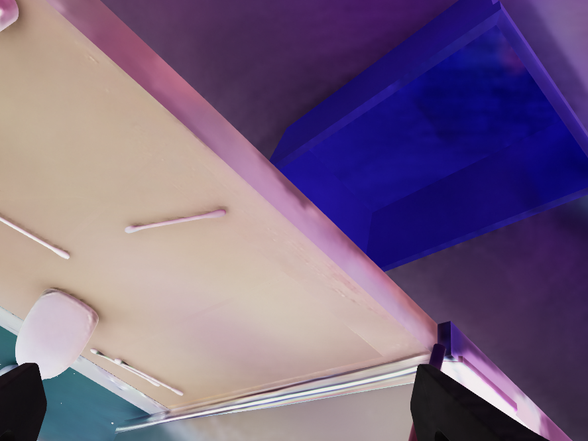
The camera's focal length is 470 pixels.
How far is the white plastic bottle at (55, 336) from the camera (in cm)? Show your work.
Actual size: about 4.8 cm
Endpoints: (24, 319), (82, 351)
Apparent size = sqrt((82 - 24)^2 + (351 - 319)^2) = 66 px
Depth = focal length * actual size / apparent size = 470 * 4.8 / 66 = 34.2 cm
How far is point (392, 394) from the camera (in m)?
0.292
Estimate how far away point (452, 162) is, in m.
1.089
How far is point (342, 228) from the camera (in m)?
1.145
